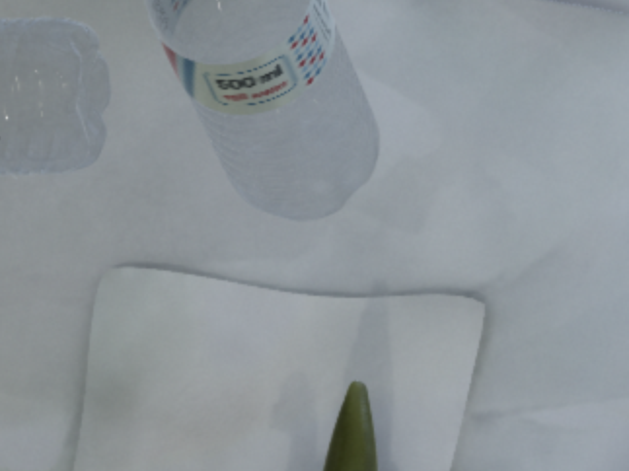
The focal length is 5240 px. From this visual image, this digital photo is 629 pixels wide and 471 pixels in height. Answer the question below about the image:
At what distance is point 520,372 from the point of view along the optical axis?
6.644 feet

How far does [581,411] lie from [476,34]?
6.97 inches

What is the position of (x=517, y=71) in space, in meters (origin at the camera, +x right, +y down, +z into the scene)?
(0.081, -0.066, 2.088)

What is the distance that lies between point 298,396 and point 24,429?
0.111 metres

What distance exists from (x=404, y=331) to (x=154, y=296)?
4.08 inches

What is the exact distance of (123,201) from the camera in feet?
6.888

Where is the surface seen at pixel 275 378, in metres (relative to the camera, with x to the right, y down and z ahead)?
(-0.015, 0.056, 2.044)

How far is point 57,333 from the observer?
6.817 feet

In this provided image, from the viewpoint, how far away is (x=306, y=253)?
2070 millimetres

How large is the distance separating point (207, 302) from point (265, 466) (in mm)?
77

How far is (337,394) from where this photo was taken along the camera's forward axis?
80.12 inches

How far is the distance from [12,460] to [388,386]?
0.498 ft

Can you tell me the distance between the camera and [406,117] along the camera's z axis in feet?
6.855

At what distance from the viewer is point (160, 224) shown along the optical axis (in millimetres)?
2091

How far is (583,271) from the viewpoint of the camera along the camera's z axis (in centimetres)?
204.0

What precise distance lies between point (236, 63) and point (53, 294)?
6.87 inches

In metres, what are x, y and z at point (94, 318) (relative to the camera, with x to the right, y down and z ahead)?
(-0.087, 0.033, 2.074)

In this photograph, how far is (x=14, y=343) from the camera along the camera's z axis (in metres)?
2.080
